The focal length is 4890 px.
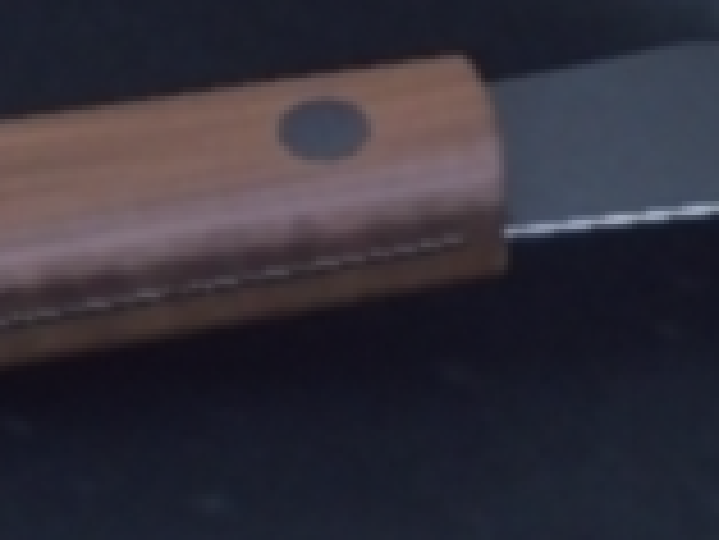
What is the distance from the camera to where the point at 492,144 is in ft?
1.004

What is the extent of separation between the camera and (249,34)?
1.130 ft

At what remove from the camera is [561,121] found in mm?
314

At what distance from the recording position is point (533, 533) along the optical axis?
0.309 metres

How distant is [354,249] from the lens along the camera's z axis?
30.5 centimetres

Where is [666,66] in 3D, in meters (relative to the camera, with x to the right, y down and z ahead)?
(0.020, -0.013, 0.317)

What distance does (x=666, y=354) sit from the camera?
1.057 ft

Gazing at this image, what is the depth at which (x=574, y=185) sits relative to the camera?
31.0 cm

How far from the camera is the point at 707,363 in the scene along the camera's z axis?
0.321 m

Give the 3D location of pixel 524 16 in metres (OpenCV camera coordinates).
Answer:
(0.012, -0.018, 0.347)

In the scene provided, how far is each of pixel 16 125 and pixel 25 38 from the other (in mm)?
35

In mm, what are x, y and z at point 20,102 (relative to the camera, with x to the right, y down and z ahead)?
(-23, -12, 338)

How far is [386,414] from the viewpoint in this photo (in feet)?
1.040
